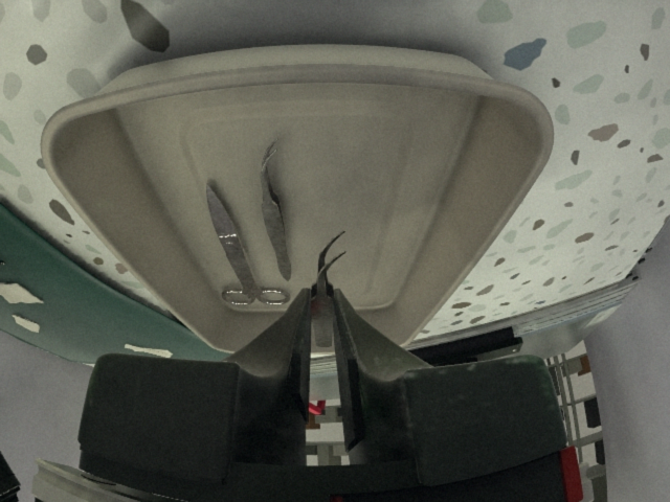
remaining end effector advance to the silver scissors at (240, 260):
38 millimeters
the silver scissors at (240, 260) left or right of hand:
left
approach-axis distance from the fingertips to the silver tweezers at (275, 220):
31 millimeters
